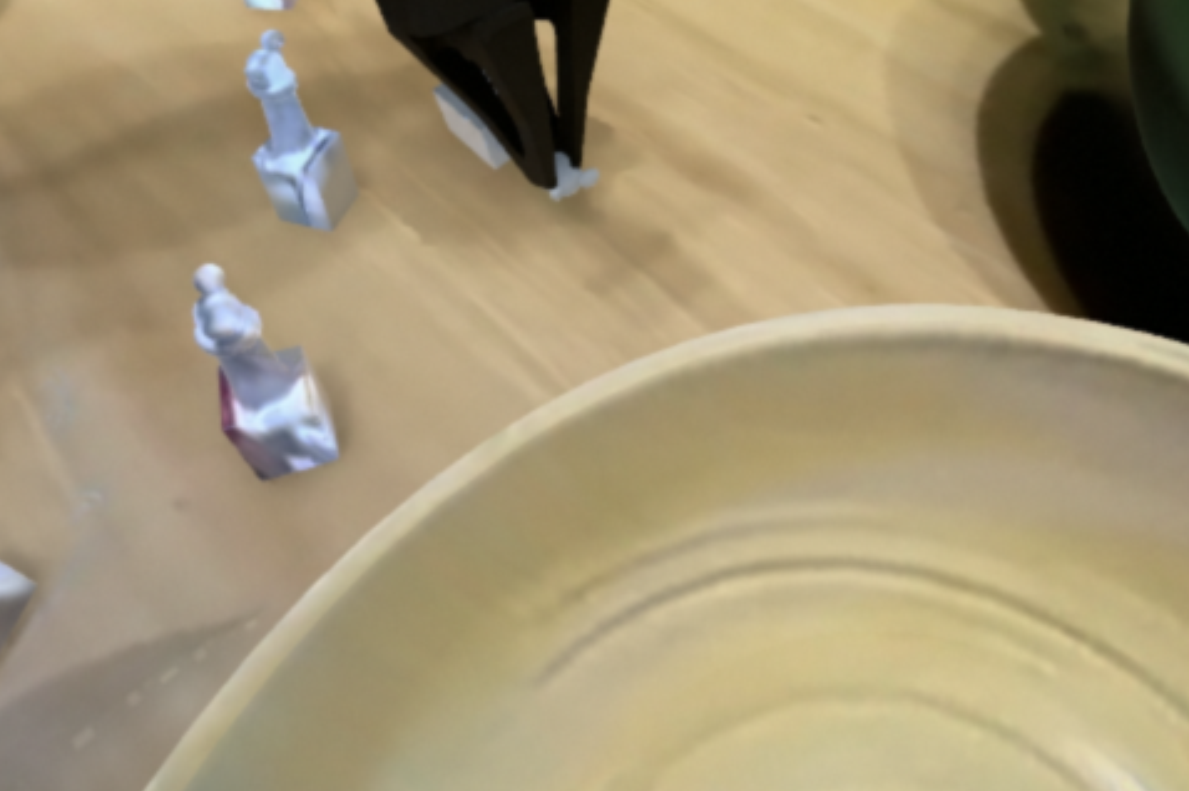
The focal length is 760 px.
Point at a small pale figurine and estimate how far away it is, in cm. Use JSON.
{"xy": [322, 182], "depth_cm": 29.0}
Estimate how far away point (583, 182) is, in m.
0.294
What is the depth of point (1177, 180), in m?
0.252
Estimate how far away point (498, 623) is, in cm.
15.2
